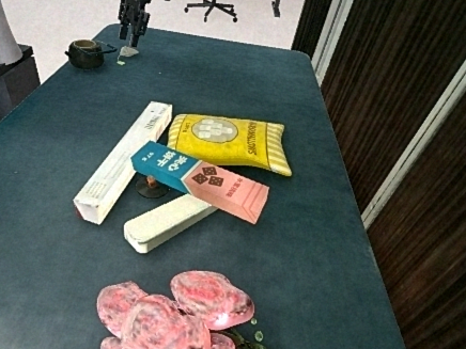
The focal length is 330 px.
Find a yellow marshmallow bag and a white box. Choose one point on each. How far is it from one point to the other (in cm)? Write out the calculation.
Yellow marshmallow bag: pixel (219, 142), depth ≈ 62.3 cm
White box: pixel (144, 237), depth ≈ 46.1 cm
Offset across the image ≈ 19.1 cm
Depth offset = 62.3 - 46.1 = 16.2 cm
Distance = √(offset across the image² + depth offset²) = √(19.1² + 16.2²) = 25.0 cm
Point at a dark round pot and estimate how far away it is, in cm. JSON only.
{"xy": [88, 53], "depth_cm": 81.0}
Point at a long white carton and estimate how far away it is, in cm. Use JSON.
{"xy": [159, 115], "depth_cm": 67.2}
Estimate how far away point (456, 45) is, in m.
0.74
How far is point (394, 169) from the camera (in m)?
0.92
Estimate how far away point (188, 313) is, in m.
0.34
